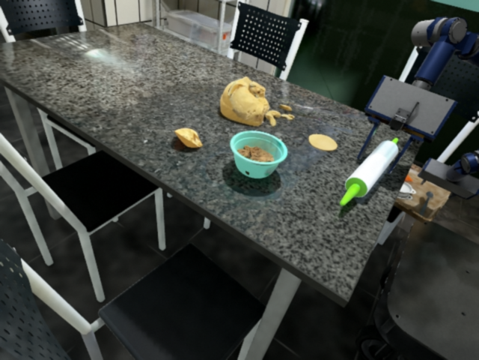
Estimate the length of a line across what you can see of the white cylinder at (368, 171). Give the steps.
True size ≈ 4.6 cm
Edges: (360, 164), (377, 179)
Size in the image = √((377 - 360)² + (179 - 164)²) = 23 px
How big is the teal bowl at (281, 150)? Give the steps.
True size ≈ 11.2 cm
Edges: (236, 134), (275, 169)
Size in the image = √((275 - 236)² + (169 - 134)²) = 52 px
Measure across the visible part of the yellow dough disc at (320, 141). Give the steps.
True size ≈ 7.6 cm
Edges: (308, 139), (337, 146)
Size in the image = √((337 - 308)² + (146 - 139)²) = 30 px
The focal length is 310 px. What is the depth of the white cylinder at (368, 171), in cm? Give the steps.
Distance = focal length × true size / size in the image = 310 × 4.6 / 23 = 62.0 cm
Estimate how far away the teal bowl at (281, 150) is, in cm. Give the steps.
Distance = focal length × true size / size in the image = 310 × 11.2 / 52 = 66.8 cm
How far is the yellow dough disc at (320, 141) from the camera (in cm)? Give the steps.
Distance = focal length × true size / size in the image = 310 × 7.6 / 30 = 78.5 cm
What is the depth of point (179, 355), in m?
0.654
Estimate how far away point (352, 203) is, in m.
0.637
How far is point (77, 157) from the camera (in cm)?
167.7
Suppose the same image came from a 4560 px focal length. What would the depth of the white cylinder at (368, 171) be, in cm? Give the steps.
Distance = focal length × true size / size in the image = 4560 × 4.6 / 23 = 912.0 cm
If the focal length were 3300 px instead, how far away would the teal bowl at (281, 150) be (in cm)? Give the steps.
Distance = focal length × true size / size in the image = 3300 × 11.2 / 52 = 710.8 cm
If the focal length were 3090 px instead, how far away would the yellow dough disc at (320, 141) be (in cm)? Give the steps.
Distance = focal length × true size / size in the image = 3090 × 7.6 / 30 = 782.8 cm
